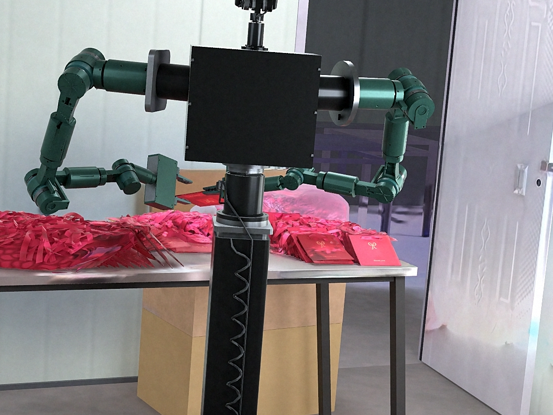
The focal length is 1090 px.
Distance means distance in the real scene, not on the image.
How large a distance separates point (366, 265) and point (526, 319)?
117.4 cm

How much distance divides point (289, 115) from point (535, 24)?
6.406 feet

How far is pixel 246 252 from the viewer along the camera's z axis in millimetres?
2746

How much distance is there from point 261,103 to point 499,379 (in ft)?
7.46

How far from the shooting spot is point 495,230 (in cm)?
454.8

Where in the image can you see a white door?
(478, 235)

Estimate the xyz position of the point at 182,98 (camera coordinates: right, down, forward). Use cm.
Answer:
(-23.4, -27.1, 270.5)

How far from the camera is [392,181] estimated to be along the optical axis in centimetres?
308.5

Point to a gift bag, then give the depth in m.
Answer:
(324,251), 3.437 m

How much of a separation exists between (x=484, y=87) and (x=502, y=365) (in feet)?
3.86

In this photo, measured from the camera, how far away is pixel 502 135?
450.9 centimetres

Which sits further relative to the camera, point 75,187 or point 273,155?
point 75,187

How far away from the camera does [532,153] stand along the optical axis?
4297 mm

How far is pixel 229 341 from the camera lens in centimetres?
278.1

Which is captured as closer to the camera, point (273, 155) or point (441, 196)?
point (273, 155)

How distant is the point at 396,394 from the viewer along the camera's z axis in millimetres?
3576

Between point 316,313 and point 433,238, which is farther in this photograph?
point 433,238

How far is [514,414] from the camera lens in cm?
438.5

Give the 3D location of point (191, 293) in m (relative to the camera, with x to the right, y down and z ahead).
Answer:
(-0.311, 0.315, 3.972)
